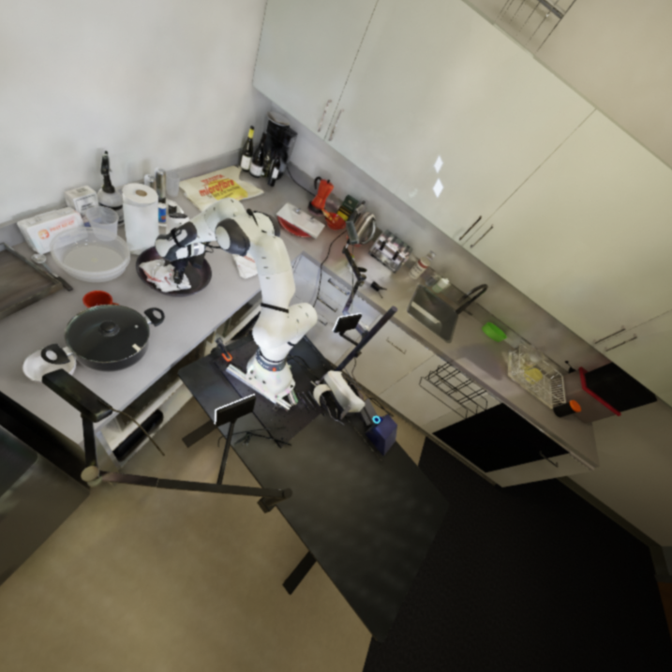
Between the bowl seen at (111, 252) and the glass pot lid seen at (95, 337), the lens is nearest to the glass pot lid.
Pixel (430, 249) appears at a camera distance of 2.2 meters.
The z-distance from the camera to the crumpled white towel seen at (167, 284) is 1.4 meters.
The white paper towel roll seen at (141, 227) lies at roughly 1.3 meters from the camera.
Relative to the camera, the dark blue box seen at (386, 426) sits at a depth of 1.4 meters.
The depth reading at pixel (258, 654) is 1.6 meters.
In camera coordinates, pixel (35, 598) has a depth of 1.4 meters.
